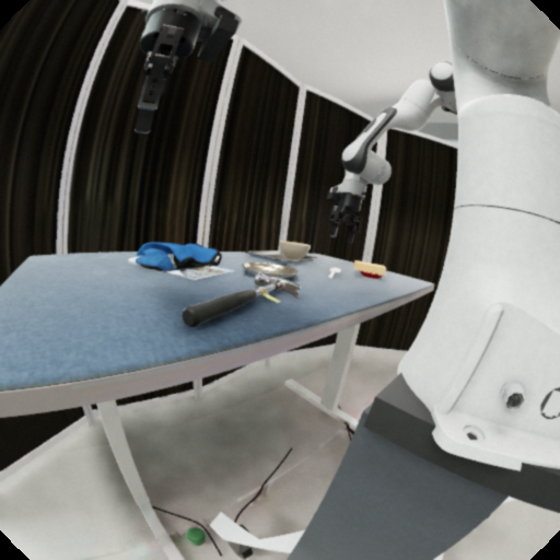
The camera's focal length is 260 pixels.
**Question:** How do the photo card @ (187,271) and the bowl @ (298,254) compare, which is closer to the camera?
**Answer:** Should be the photo card.

**Question:** How far from the camera would you say the blue cloth @ (155,251) is in centimetres?
**Answer:** Roughly 55.6 centimetres.

**Question:** Of the hammer @ (199,315) and the spot at pixel (421,300), which one is farther from the camera?
**Answer:** The spot at pixel (421,300) is further away.

